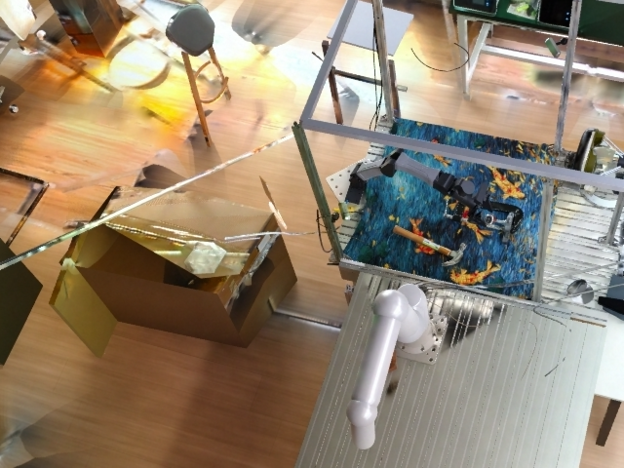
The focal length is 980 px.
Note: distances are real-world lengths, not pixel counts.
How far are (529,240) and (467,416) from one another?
0.86m

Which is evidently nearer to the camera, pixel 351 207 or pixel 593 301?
pixel 593 301

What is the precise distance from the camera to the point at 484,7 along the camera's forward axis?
15.984 feet

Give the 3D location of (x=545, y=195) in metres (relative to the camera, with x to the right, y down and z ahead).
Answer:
(0.775, -0.128, 3.256)

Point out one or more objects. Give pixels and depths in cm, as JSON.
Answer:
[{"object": "hammer", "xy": [456, 253], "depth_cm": 423.3}, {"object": "metal clamp", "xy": [510, 217], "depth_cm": 421.0}]

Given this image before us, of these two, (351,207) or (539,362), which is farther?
(351,207)

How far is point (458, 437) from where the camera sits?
12.495ft

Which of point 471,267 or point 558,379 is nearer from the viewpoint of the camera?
point 558,379

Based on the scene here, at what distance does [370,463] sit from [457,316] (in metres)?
0.71

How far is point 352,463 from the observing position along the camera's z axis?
3.82 meters

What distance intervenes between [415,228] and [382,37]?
85.2cm

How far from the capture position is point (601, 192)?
4312 millimetres

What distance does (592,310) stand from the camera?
404.9 centimetres

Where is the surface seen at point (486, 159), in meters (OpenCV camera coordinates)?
(0.573, -0.245, 3.230)

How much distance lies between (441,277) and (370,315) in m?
0.36

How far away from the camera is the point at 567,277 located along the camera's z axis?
4.14m

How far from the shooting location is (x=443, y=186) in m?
3.98

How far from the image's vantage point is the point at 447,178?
399.6cm
